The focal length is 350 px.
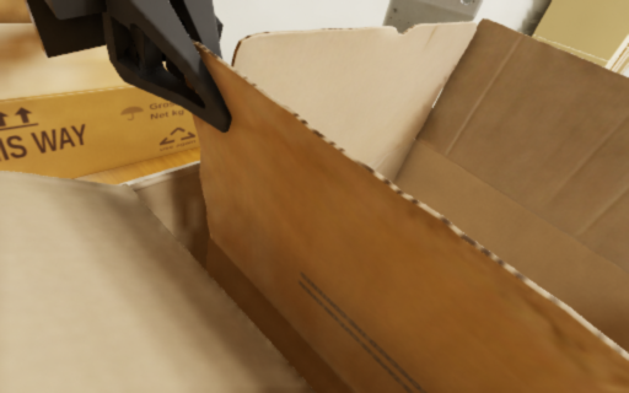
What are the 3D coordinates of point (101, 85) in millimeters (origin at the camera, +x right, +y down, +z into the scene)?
(-346, -180, 564)

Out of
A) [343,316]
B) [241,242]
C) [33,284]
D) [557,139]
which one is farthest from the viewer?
[557,139]

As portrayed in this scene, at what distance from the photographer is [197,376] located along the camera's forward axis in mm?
146

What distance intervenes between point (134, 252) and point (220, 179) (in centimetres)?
6.7

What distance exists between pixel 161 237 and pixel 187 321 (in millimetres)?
74

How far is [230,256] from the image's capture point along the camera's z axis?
296mm

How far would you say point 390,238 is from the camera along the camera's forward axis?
0.431 ft

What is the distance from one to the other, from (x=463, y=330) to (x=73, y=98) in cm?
61.9

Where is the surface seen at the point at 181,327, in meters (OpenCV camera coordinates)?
(-0.064, 0.062, 0.166)

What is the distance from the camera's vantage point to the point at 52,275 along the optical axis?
5.92 inches

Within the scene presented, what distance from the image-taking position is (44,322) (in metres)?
0.130

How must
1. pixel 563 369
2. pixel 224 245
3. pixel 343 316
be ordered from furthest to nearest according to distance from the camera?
pixel 224 245, pixel 343 316, pixel 563 369

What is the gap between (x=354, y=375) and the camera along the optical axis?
22.4cm

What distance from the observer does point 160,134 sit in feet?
2.219

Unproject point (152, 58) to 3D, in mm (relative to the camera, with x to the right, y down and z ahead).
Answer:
(-89, -76, 192)

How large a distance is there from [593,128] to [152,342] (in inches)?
19.38

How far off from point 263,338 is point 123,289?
76 millimetres

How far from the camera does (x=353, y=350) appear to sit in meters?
0.206

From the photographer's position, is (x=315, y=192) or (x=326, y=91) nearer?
(x=315, y=192)

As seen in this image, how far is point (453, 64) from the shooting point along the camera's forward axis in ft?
1.517

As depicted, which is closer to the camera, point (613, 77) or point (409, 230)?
point (409, 230)

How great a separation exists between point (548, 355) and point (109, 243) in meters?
0.203

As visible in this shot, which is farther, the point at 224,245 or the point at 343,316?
the point at 224,245
